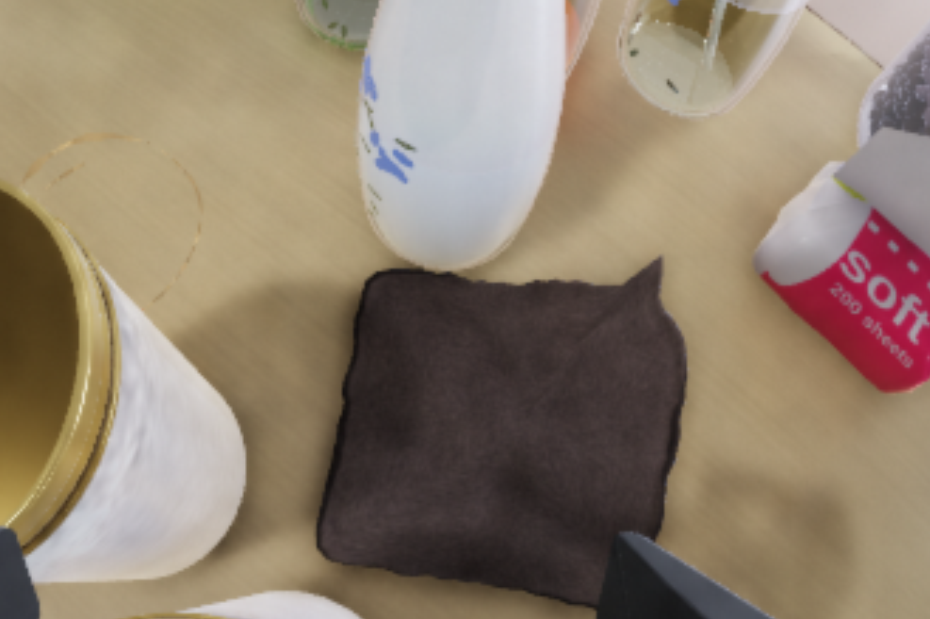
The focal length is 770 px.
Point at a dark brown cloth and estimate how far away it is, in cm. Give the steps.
Pixel: (561, 431)
Edges: (342, 382), (677, 441)
Size in pixels = sqrt((677 - 342)**2 + (441 - 382)**2) = 340 px
True size ~ 13.9 cm
Distance from the camera = focal length * true size / size in pixels = 770 * 13.9 / 340 = 31.5 cm
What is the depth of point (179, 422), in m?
0.201
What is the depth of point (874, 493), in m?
0.300
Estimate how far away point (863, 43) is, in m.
0.352
